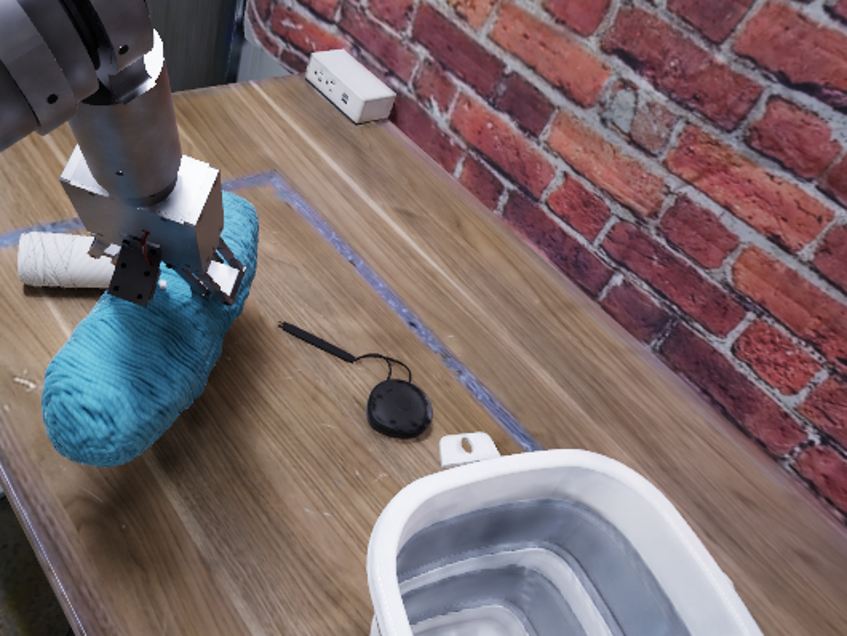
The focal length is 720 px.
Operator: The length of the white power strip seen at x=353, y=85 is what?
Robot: 15.6 cm.
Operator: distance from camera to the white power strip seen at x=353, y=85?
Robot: I'd estimate 110.6 cm.
